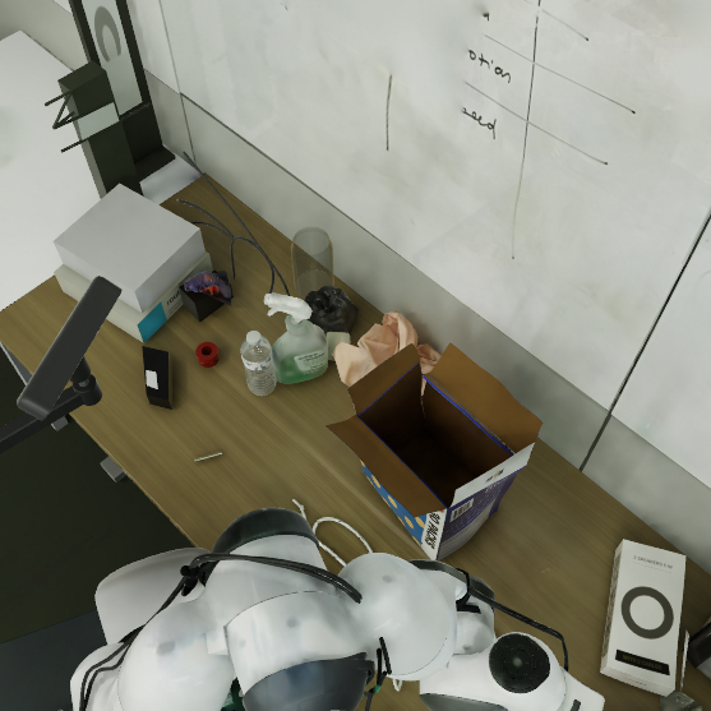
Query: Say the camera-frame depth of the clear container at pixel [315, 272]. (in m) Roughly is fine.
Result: 1.8 m
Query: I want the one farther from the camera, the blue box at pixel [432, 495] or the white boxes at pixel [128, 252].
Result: the white boxes
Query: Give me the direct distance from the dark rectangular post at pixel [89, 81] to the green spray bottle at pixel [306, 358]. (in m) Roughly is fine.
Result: 0.7 m
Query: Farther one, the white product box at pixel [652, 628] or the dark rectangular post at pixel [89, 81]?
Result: the dark rectangular post
